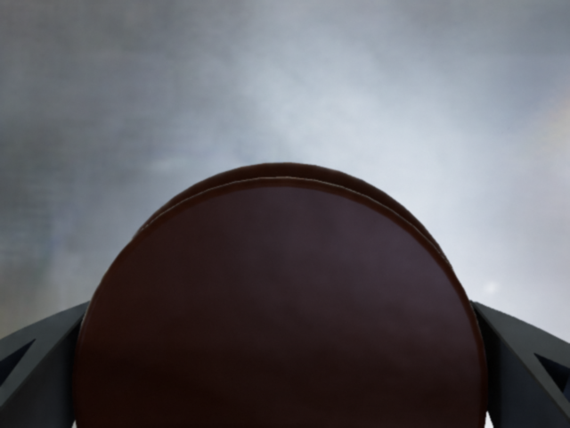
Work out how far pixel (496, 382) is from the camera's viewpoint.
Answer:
4.1 inches
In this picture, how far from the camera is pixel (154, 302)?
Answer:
4.0 inches
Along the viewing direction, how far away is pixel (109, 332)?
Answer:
4.0 inches
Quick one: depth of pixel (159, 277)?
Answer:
4.0 inches
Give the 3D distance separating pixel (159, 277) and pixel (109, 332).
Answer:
0.5 inches
